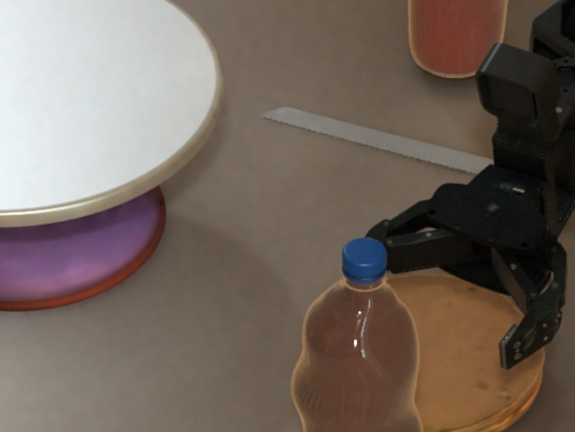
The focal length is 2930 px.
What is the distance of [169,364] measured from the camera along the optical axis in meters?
2.144

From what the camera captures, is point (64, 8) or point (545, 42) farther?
point (64, 8)

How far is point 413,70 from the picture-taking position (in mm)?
2420

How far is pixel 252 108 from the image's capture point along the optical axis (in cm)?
238.2

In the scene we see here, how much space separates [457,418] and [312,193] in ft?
0.980

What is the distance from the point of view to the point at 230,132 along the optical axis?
2358 millimetres

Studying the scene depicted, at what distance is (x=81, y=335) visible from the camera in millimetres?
2169

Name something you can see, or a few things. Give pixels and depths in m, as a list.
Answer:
- bread knife (359, 134): 2.351 m
- white purple turntable (62, 96): 2.173 m
- brown syrup bottle (355, 403): 1.840 m

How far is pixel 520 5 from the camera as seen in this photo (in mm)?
2490

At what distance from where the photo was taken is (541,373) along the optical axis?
6.924 feet

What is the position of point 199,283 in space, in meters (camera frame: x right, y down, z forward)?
(-0.067, 0.051, 2.214)

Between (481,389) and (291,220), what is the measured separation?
258 millimetres

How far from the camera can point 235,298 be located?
2.200 meters

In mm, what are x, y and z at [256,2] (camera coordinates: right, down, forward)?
(-27, -182, 2497)

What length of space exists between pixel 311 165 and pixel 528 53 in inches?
16.35

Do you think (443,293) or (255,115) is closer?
(443,293)

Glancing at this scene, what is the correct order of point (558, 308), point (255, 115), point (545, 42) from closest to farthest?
1. point (558, 308)
2. point (545, 42)
3. point (255, 115)

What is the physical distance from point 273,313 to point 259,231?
0.317 ft
